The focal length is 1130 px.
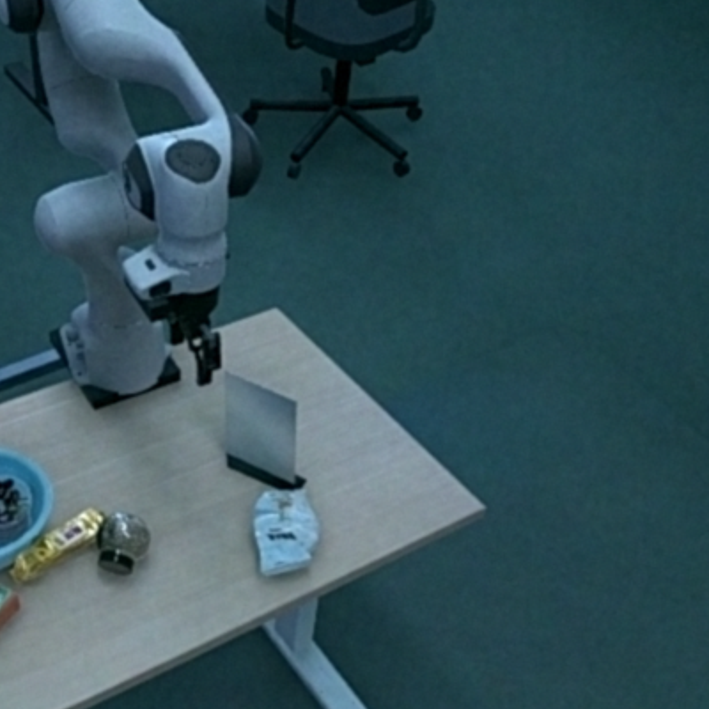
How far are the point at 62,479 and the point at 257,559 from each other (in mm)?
357

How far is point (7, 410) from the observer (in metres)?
1.91

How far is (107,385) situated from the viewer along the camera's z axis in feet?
6.33

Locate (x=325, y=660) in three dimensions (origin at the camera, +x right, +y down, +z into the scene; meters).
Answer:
(-0.061, 0.667, 2.419)

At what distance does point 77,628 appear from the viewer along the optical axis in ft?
5.24

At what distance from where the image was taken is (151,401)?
1962mm

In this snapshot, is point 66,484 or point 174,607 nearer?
point 174,607

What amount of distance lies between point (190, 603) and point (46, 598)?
217 millimetres

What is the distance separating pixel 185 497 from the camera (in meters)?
1.81

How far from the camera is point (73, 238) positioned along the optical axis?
1.70 meters

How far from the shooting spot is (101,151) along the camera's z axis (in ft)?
5.68

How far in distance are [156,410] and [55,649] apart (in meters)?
0.51

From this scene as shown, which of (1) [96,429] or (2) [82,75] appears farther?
(1) [96,429]

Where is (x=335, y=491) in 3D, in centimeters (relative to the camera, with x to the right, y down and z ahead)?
(-3.0, 22.6, 185.2)

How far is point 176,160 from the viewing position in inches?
53.34

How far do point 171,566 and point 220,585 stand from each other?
0.09 m

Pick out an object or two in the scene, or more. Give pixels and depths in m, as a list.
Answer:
- white panel (263,451): 1.826 m
- round clear jar (133,529): 1.647 m
- gold snack package (38,564): 1.636 m

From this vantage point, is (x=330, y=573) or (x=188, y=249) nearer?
(x=188, y=249)
